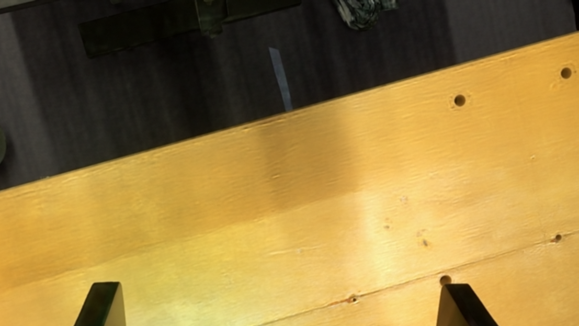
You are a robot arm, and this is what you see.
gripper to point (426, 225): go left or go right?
right
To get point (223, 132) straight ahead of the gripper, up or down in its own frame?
down
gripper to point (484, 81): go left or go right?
right
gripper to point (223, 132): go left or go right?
left
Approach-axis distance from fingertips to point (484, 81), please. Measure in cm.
28.1
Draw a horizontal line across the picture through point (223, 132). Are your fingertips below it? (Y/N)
Y
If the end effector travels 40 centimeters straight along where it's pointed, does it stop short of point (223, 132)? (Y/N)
N
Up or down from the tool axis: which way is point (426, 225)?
down
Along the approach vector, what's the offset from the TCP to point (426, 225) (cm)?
25.0
